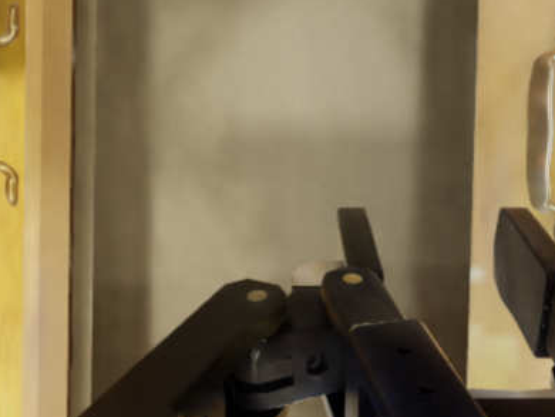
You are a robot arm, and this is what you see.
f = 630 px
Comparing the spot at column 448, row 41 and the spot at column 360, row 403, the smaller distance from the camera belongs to the spot at column 360, row 403.
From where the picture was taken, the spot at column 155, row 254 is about 20.8 inches away.
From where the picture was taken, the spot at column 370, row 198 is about 23.4 inches away.
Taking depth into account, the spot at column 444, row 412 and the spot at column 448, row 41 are 22.9 inches apart.
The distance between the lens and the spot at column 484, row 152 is 13.8 inches.
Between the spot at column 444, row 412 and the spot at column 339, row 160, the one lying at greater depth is the spot at column 339, row 160.
